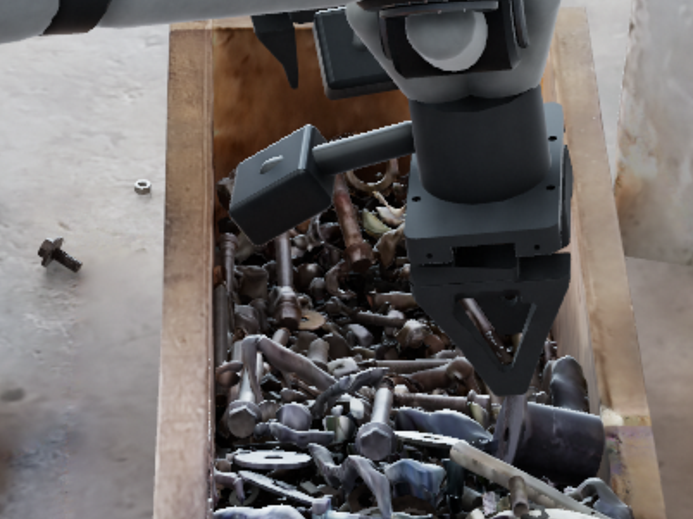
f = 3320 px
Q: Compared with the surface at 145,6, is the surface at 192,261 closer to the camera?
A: no
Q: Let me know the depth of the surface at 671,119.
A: ~199 centimeters
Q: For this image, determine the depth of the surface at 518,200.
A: ~139 centimeters
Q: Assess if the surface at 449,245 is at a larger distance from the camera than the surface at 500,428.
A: no
